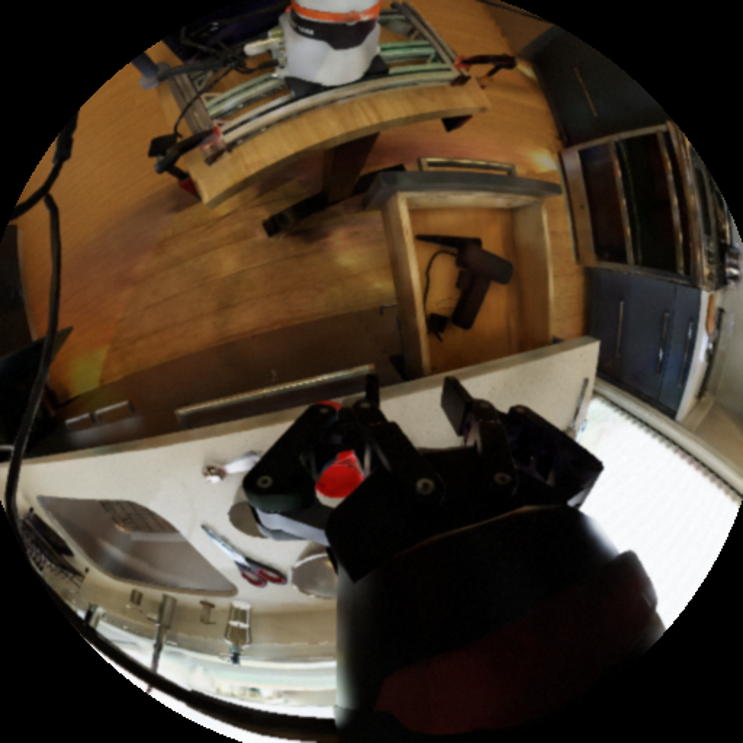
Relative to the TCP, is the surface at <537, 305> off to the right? yes
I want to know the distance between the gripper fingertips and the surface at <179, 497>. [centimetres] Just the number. 41.8
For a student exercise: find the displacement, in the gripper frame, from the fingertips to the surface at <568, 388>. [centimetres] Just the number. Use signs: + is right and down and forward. [32.0, 9.7, 17.7]
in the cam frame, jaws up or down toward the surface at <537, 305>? up
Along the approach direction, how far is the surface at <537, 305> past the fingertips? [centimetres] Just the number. 27.6
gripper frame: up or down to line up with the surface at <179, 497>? down
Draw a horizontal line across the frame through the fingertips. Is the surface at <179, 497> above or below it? below
